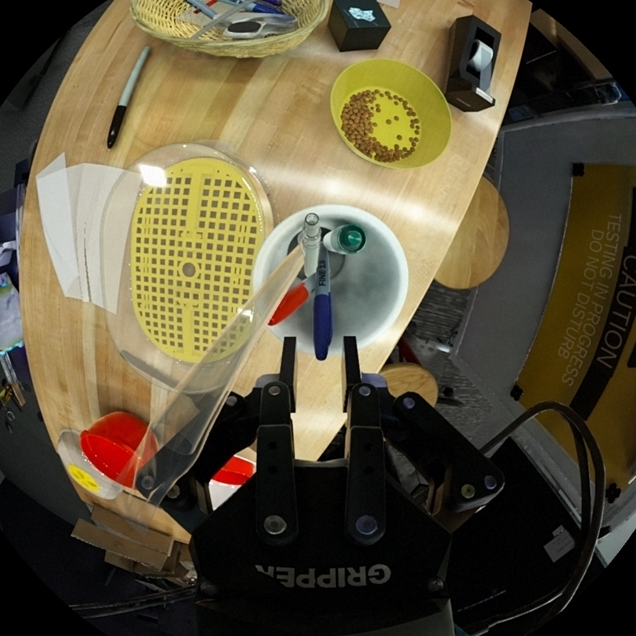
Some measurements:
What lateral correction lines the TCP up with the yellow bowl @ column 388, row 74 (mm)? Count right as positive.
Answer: 69
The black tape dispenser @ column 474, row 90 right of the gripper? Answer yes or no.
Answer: Yes.
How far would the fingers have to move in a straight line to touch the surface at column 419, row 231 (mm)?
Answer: 201
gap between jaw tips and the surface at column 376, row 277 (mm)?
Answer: 67
